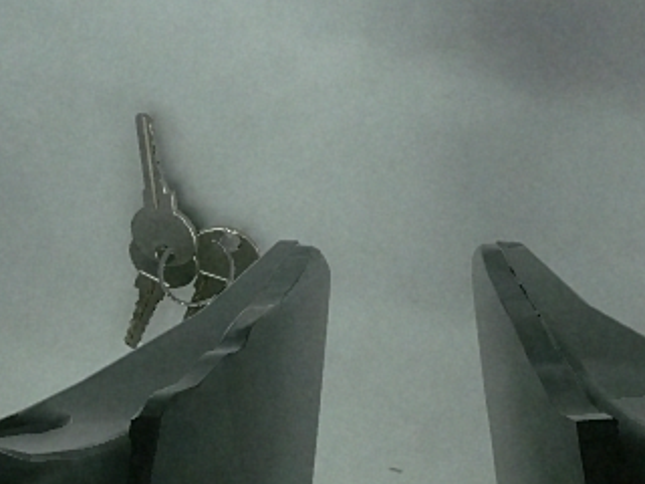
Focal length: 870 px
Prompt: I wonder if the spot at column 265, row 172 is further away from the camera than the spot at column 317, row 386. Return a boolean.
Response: True

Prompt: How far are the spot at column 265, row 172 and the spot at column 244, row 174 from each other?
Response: roughly 0.5 cm

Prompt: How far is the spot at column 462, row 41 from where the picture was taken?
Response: It's roughly 20.9 cm from the lens.

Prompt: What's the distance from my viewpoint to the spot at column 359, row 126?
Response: Looks like 22.4 cm.

